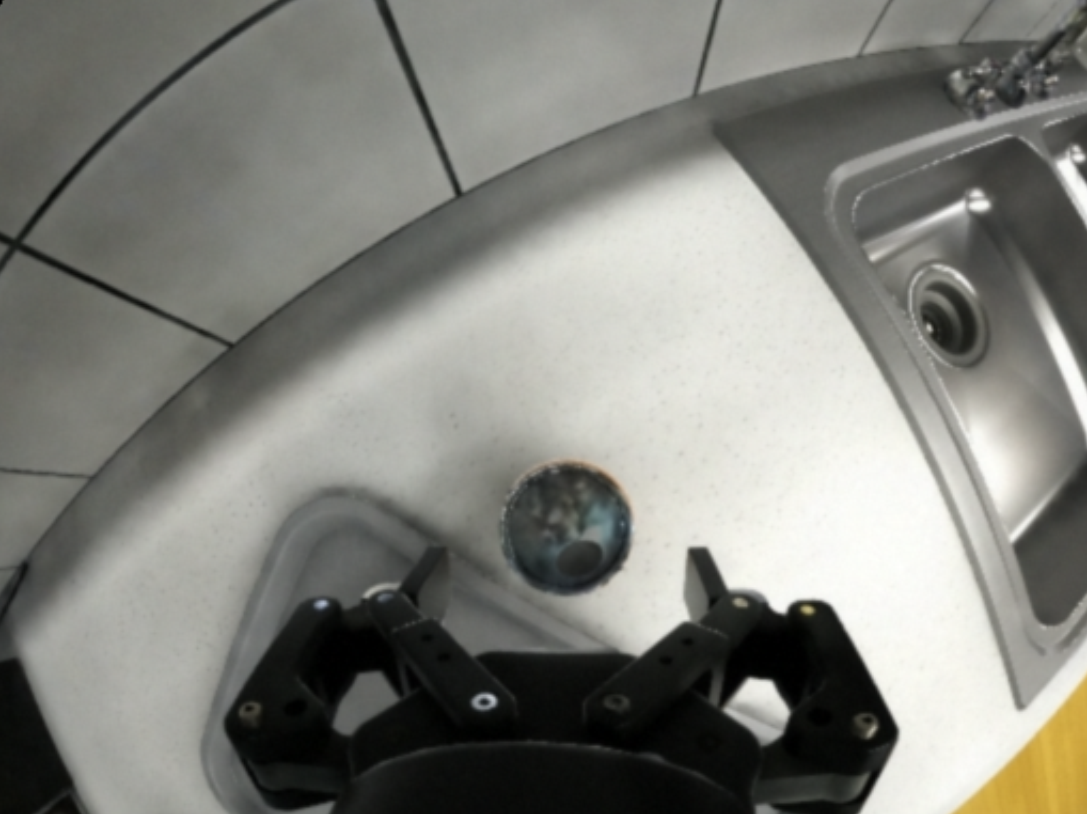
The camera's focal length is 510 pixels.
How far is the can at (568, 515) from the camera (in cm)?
20.5
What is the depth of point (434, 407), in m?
0.312
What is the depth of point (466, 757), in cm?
5.5
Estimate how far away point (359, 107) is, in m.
0.200
